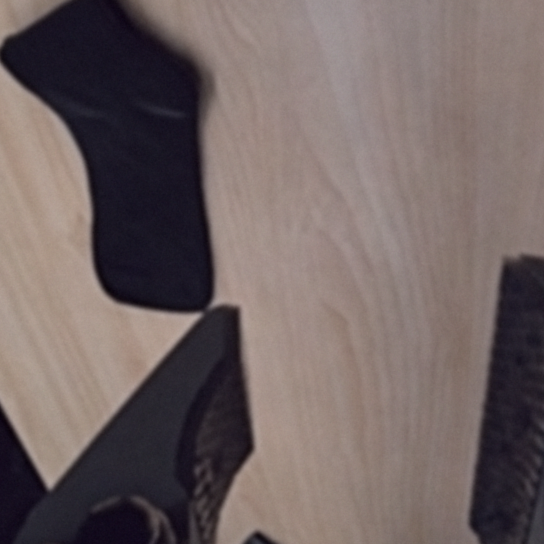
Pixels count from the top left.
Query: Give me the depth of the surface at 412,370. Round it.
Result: 38cm.
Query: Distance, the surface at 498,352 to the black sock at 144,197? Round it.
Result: 32cm.
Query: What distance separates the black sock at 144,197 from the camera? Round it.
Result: 39cm.
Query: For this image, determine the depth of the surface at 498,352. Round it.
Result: 9cm.
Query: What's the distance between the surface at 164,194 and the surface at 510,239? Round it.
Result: 19cm.
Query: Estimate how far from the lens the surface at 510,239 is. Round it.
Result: 30cm.
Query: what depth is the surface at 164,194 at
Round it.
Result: 38cm.
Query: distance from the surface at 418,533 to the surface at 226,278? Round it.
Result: 23cm.
